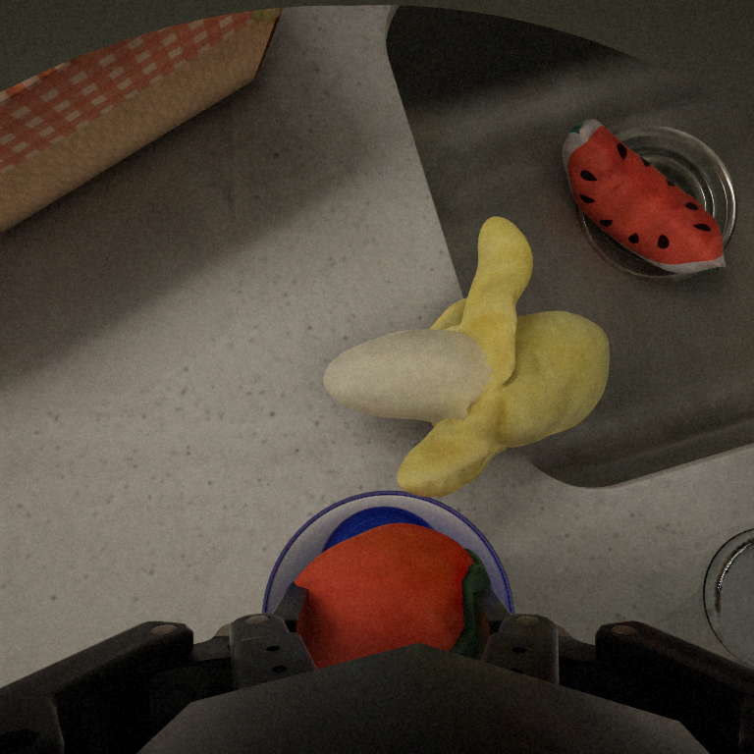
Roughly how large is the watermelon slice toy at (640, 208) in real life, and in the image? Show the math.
True size ≈ 12.8 cm
Endpoints: (563, 146), (718, 270)
Size in pixels = √((718 − 563)² + (270 − 146)²) = 198 px
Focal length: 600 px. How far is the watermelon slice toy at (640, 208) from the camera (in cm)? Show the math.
Depth = focal length × true size ÷ size in pixels = 600 × 12.8 ÷ 198 = 38.8 cm
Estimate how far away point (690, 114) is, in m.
0.443
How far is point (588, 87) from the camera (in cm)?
43.5
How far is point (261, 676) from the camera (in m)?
0.088
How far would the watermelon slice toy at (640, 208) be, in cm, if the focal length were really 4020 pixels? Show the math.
Depth = focal length × true size ÷ size in pixels = 4020 × 12.8 ÷ 198 = 259.9 cm
